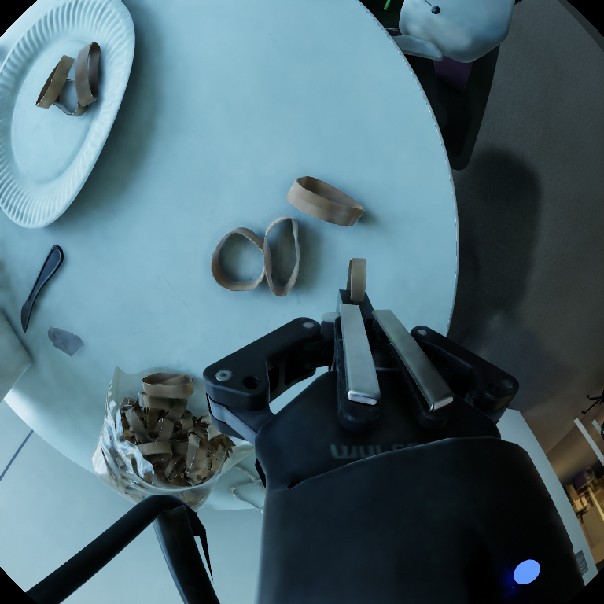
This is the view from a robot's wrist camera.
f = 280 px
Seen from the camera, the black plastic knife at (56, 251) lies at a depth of 189 mm.
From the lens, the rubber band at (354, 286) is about 148 mm away.
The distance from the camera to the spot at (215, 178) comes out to 168 mm.
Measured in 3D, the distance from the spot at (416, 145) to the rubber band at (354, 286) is 107 mm.
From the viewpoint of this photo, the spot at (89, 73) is 117 mm away.
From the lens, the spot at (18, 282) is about 208 mm away.
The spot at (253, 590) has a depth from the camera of 470 mm.
